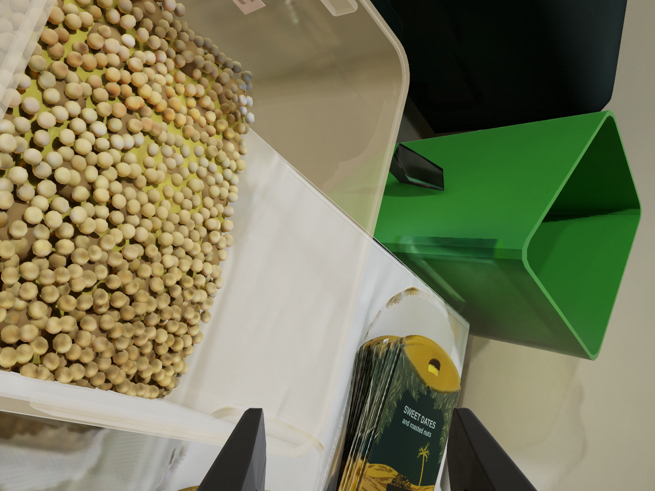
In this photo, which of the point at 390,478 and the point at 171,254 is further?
the point at 390,478

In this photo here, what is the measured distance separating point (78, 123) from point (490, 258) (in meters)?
0.536

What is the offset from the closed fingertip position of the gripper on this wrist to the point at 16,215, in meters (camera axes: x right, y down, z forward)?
(-0.149, -0.051, 0.151)

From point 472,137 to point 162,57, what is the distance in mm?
849

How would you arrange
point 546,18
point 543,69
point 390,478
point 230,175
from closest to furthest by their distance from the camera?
point 230,175 → point 390,478 → point 546,18 → point 543,69

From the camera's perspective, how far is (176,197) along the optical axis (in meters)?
0.360

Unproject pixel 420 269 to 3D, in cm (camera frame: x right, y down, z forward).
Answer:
(13.2, 3.4, 83.9)

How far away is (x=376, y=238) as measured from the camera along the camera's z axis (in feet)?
2.787

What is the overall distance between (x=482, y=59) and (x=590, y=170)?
314 millimetres

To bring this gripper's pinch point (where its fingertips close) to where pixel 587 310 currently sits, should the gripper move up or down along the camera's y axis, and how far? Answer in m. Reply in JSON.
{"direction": "down", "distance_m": 0.083}

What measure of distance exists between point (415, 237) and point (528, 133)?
1.230 ft

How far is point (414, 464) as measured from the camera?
63.3 cm

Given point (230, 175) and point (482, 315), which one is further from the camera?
point (482, 315)

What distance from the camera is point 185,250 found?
1.187 feet

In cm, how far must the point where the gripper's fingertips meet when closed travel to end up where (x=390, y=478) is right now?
52.2

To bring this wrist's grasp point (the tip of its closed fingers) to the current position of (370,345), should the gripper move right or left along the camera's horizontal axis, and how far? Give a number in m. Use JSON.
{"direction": "right", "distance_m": 0.037}

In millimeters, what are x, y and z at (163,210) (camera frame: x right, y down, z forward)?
(-95, -20, 342)

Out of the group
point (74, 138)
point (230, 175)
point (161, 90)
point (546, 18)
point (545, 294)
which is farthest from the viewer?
point (546, 18)

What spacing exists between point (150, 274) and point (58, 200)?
65 millimetres

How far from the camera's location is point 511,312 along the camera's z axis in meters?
0.885

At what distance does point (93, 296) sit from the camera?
299 millimetres

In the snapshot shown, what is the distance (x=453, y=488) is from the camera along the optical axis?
4.62 inches

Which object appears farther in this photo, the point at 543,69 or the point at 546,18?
the point at 543,69

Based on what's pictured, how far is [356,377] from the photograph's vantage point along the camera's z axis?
60.9 cm

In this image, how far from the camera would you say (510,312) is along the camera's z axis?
0.884m

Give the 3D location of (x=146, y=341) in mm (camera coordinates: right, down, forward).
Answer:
(-102, 54, 334)

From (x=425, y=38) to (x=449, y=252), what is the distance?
59.3 centimetres
